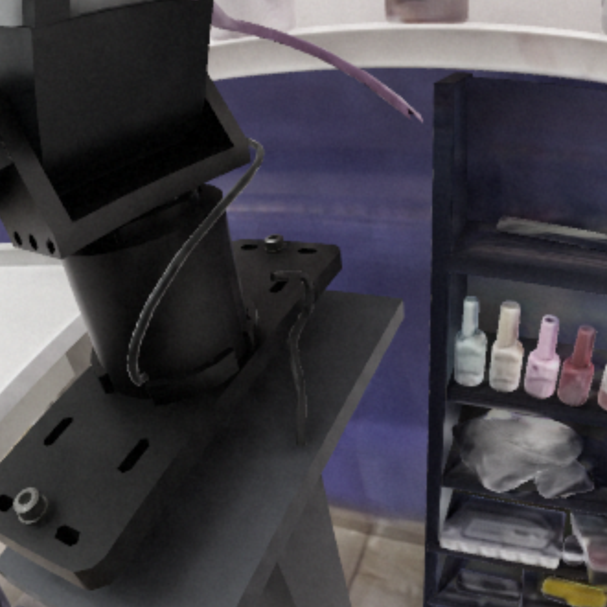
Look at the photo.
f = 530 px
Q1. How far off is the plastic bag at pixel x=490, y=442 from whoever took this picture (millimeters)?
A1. It's roughly 462 millimeters from the lens.

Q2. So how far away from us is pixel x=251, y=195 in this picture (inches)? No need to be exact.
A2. Depth: 29 inches.

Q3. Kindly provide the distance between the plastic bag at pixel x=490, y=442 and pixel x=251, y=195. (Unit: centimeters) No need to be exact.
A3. They're about 47 centimeters apart.

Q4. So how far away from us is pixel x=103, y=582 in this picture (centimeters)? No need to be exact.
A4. 13 centimeters or so.

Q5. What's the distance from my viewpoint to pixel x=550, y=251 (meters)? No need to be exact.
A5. Maybe 0.38 meters.

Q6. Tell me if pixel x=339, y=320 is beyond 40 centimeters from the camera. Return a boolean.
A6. false

